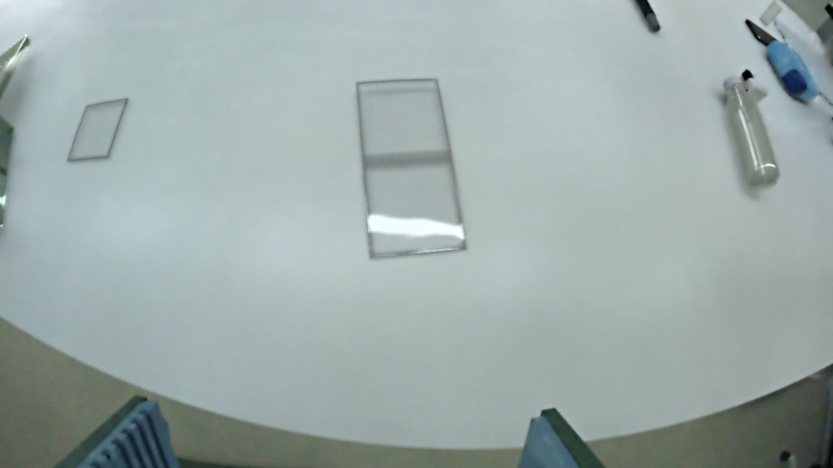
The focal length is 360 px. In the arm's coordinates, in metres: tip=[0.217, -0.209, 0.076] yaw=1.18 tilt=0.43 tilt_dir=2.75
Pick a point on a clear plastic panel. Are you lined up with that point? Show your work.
Clear plastic panel: pixel (397, 166)
Spot straight below the gripper: (356, 395)
Gap right in the image ≈ 0.020 m
Gap up in the image ≈ 0.119 m
Image right, in the arm's axes = (cos(yaw), sin(yaw)) = (cos(1.18), sin(1.18)) = (0.381, 0.925)
Image up, in the arm's axes = (-sin(yaw), cos(yaw)) = (-0.925, 0.381)
Move = gap right × image right + gap up × image up = 0.020 × (0.381, 0.925) + 0.119 × (-0.925, 0.381) = (-0.102, 0.064) m
Target = tip + move = (0.217, -0.209) + (-0.102, 0.064) = (0.115, -0.145) m
Length of the move = √((-0.102)² + 0.064²) = 0.120 m
Lined up (within 0.02 m)? 0.120 ≥ 0.02, so no
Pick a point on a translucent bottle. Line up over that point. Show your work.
Translucent bottle: pixel (752, 158)
Spot straight below the gripper: (356, 395)
Gap right in the image ≈ 0.327 m
Gap up in the image ≈ 0.135 m
Image right, in the arm's axes = (cos(yaw), sin(yaw)) = (cos(1.18), sin(1.18)) = (0.381, 0.925)
Image up, in the arm's axes = (-sin(yaw), cos(yaw)) = (-0.925, 0.381)
Move = gap right × image right + gap up × image up = 0.327 × (0.381, 0.925) + 0.135 × (-0.925, 0.381) = (0.000, 0.354) m
Target = tip + move = (0.217, -0.209) + (0.000, 0.354) = (0.217, 0.145) m
Length of the move = √(0.000² + 0.354²) = 0.354 m
Lined up to begin with (within 0.02 m)? 0.354 ≥ 0.02, so no
